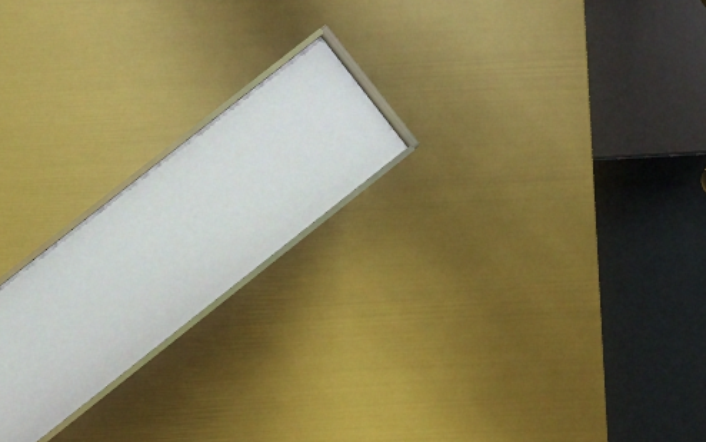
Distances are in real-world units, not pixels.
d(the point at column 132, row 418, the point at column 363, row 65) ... 0.236 m.
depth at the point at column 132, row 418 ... 0.476 m.
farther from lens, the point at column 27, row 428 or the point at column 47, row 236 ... The point at column 47, row 236.
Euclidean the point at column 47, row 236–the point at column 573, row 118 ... 0.304 m.
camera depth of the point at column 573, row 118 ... 0.489 m.
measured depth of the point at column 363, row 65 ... 0.478 m.
